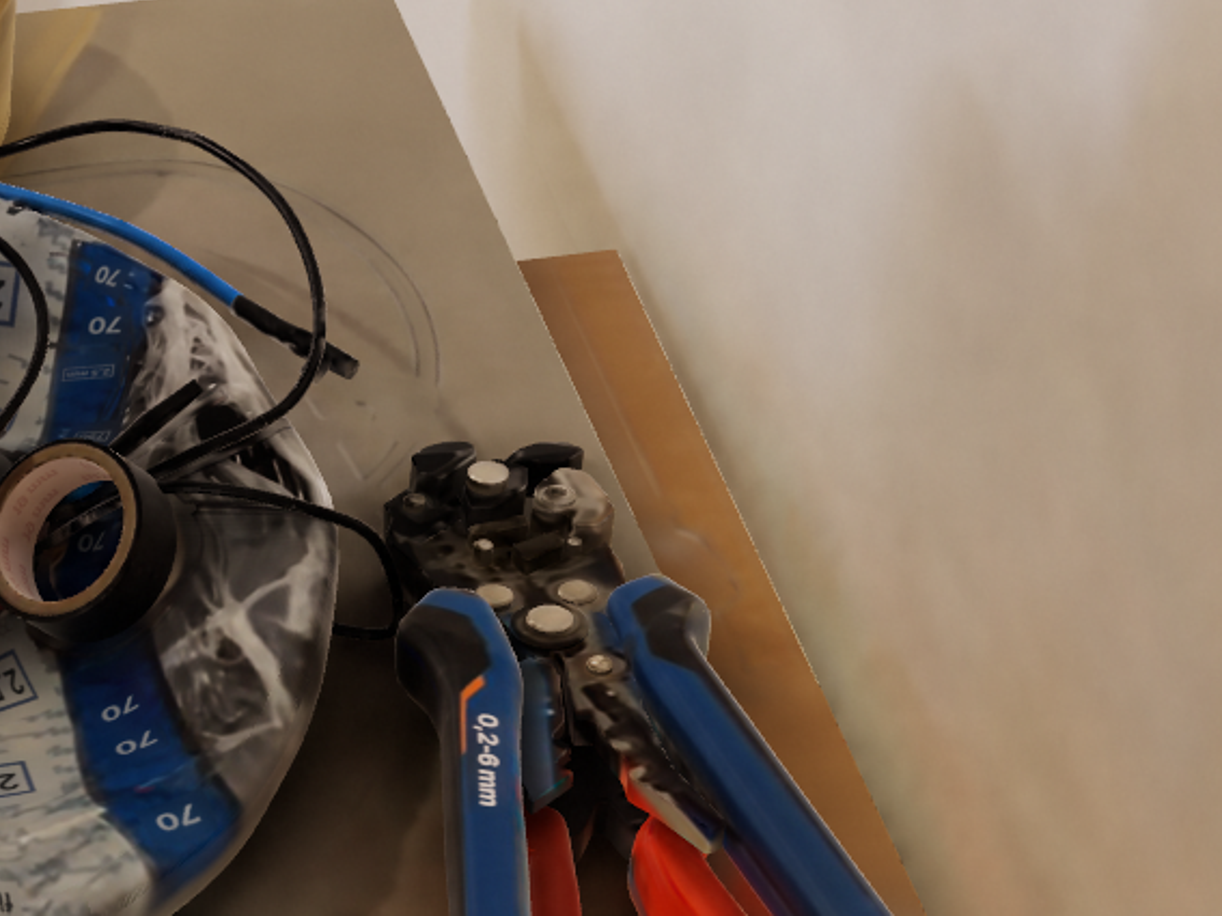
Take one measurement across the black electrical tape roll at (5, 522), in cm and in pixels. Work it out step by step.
True size ~ 4.1 cm
Opposite edges: (25, 621), (128, 461)
Size in the image = sqrt((128 - 25)**2 + (621 - 461)**2) = 190 px
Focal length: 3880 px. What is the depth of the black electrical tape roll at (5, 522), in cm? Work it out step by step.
Distance from the camera = focal length * true size / size in the image = 3880 * 4.1 / 190 = 83.7 cm
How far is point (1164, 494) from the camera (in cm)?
71.4
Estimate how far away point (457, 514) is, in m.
0.896
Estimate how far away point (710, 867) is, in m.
0.813
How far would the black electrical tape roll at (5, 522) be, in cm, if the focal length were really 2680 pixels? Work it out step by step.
Distance from the camera = focal length * true size / size in the image = 2680 * 4.1 / 190 = 57.8 cm
